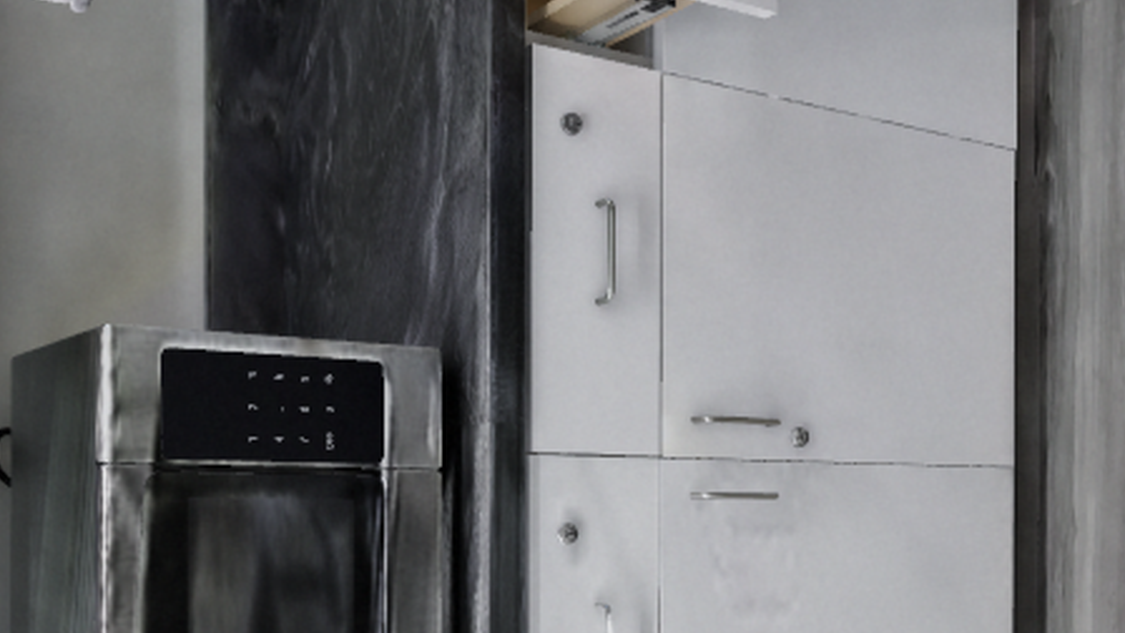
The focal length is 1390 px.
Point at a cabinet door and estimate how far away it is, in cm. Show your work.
Location: (824, 355)
Endpoints: (833, 461), (840, 113)
Apparent span = √((840 − 833)² + (461 − 113)²) = 348 px
Real span ≈ 40.9 cm
Distance = focal length × real span ÷ apparent span = 1390 × 40.9 ÷ 348 = 163.4 cm
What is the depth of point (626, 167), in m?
1.454
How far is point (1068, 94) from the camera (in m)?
1.856
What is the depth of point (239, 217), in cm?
181.2
